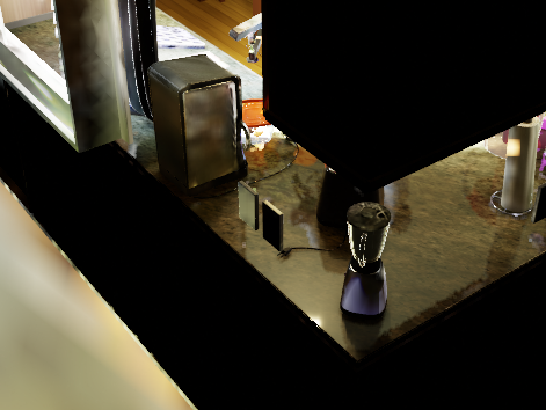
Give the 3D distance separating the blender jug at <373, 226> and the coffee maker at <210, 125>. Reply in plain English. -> That's roughly 2.3ft.
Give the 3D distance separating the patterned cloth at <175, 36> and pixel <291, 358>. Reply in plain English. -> That's roughly 5.2ft.
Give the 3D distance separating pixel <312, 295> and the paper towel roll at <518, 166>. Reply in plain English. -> That's roughly 2.4ft.
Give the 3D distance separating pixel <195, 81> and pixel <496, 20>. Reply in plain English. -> That's roughly 3.2ft.
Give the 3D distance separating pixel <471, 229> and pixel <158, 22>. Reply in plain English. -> That's roughly 5.7ft.
